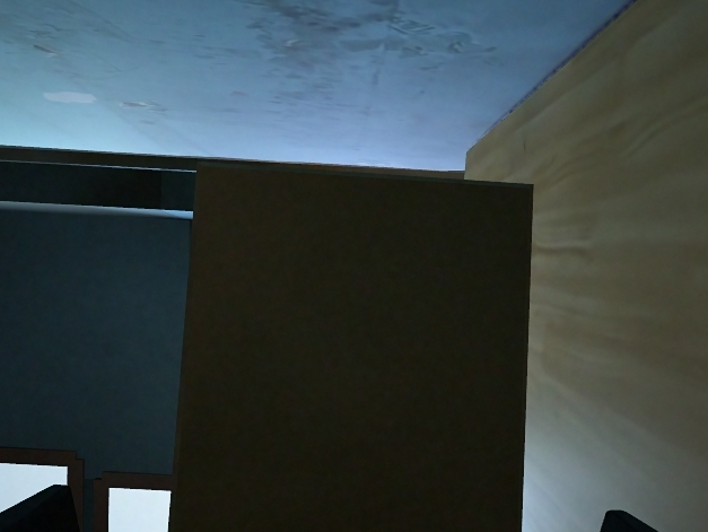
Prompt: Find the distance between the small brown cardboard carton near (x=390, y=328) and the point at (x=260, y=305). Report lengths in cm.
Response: 3.2 cm.

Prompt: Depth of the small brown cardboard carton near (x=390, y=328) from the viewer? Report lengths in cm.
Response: 13.8 cm.

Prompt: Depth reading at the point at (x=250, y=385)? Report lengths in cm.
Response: 13.3 cm.

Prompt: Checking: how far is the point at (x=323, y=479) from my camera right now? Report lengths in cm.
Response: 13.0 cm.

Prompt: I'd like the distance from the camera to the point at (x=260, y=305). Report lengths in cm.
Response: 13.7 cm.

